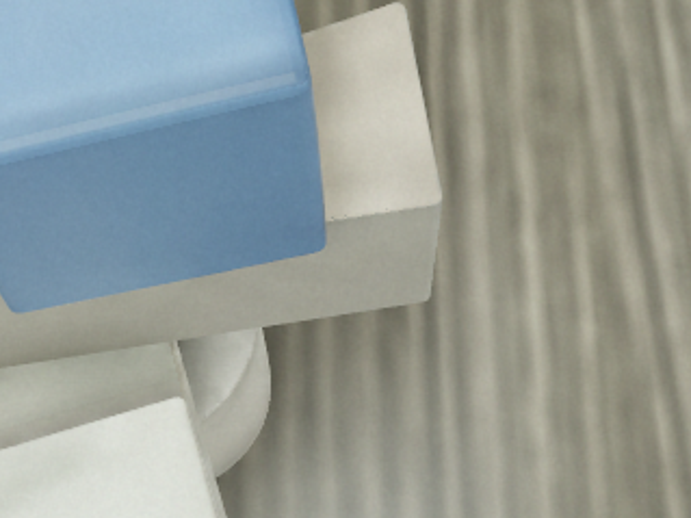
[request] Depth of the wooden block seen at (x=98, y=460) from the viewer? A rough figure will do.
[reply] The camera is 0.15 m from the wooden block seen at (x=98, y=460).
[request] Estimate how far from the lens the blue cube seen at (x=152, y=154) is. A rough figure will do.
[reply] 0.12 m.
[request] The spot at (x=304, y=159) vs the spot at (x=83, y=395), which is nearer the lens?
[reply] The spot at (x=304, y=159) is nearer the lens.
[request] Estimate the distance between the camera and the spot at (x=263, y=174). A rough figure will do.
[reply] 0.12 m, roughly.
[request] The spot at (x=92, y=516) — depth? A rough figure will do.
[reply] It's 0.15 m away.
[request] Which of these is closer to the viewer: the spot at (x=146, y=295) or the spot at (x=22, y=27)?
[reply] The spot at (x=22, y=27), by the look of it.
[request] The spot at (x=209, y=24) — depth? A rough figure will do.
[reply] Its depth is about 0.11 m.
